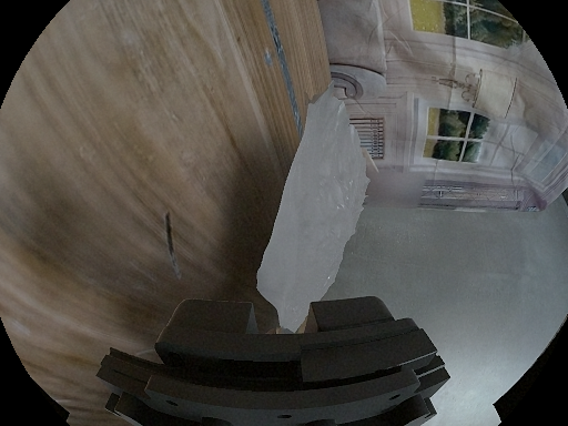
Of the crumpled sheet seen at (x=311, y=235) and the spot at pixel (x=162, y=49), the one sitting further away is the crumpled sheet seen at (x=311, y=235).
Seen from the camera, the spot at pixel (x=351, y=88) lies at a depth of 421 mm.
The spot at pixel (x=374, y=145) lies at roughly 535 mm from the camera.
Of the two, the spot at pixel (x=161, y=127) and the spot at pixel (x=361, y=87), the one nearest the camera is the spot at pixel (x=161, y=127).
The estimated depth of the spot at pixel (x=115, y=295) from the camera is 65 mm.
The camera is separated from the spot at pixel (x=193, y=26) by 74 mm.
